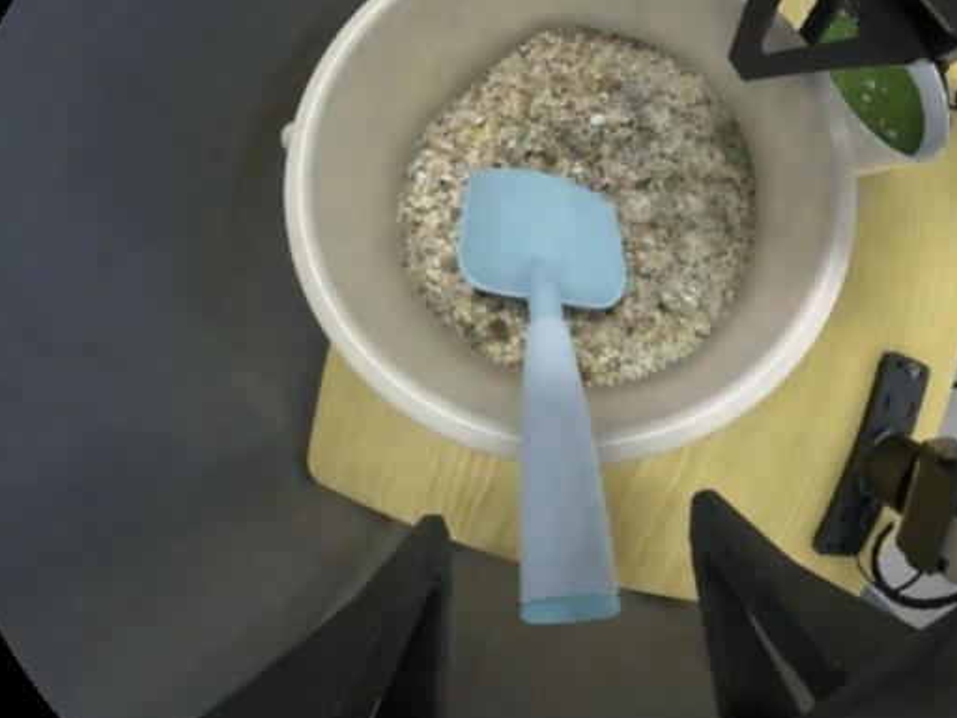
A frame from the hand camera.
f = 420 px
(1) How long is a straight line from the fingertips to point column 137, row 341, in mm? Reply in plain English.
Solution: From the fingertips, the distance to point column 137, row 341 comes to 220mm.
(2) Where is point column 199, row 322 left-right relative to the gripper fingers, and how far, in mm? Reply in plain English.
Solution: The left/right gap between the gripper fingers and point column 199, row 322 measures 203mm to the left.
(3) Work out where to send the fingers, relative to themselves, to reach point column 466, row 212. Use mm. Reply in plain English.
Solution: For the jaws to reach point column 466, row 212, they need to travel 35mm to the left, 51mm up and 110mm forward.
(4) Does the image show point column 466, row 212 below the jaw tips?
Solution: No.
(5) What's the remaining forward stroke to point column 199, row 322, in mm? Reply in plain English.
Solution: Along the gripper's pointing direction, point column 199, row 322 lies ahead of the fingertips by 112mm.
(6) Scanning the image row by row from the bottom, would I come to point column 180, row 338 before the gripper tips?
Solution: No.
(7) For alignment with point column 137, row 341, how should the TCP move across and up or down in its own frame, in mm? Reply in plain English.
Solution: To line the gripper up with point column 137, row 341 in its own frame, it should move 209mm to the left and 11mm up.
